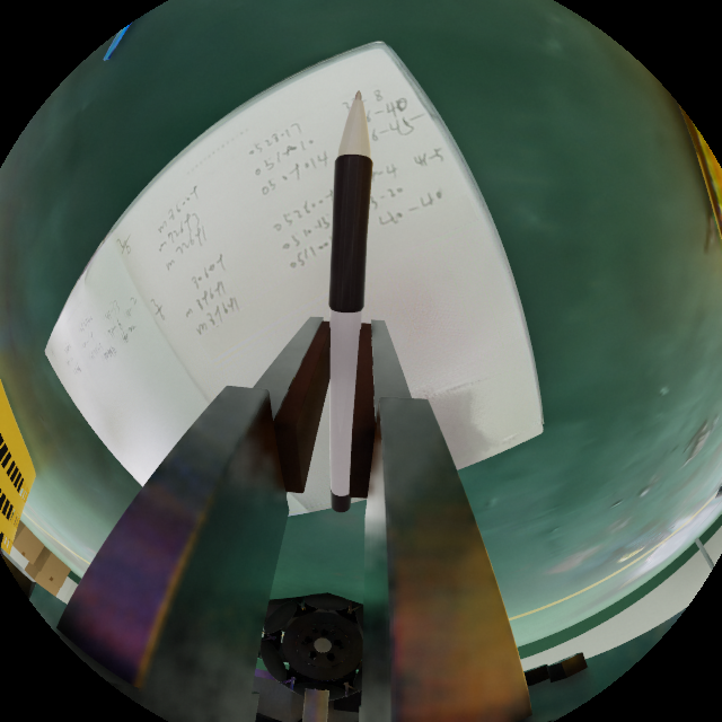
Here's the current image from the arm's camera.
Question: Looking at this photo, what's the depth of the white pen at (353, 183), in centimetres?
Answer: From the lens, the white pen at (353, 183) is about 5.4 cm away.

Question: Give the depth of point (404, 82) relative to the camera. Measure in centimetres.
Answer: Point (404, 82) has a depth from the camera of 6.8 cm.

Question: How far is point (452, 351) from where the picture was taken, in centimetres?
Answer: In camera coordinates, point (452, 351) has a depth of 11.4 cm.

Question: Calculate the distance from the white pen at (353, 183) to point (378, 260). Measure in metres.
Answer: The distance of the white pen at (353, 183) from point (378, 260) is about 0.046 m.

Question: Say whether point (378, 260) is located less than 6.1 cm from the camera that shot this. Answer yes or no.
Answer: no

